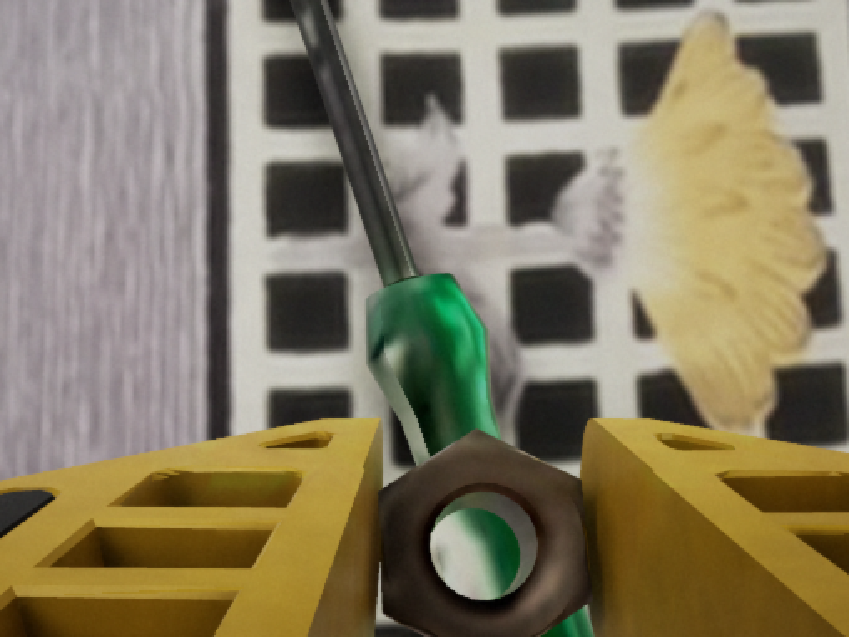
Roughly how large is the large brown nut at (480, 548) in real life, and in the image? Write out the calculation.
Actual size ≈ 2.1 cm
Endpoints: (385, 615), (581, 480)
Apparent size = √((581 − 385)² + (615 − 480)²) = 238 px
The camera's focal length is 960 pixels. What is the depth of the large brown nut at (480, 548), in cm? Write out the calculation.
Distance = focal length × actual size / apparent size = 960 × 2.1 / 238 = 8.5 cm
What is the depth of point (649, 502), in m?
0.070
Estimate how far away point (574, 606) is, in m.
0.084
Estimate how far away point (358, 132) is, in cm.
15.9
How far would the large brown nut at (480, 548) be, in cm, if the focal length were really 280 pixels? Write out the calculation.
Distance = focal length × actual size / apparent size = 280 × 2.1 / 238 = 2.5 cm
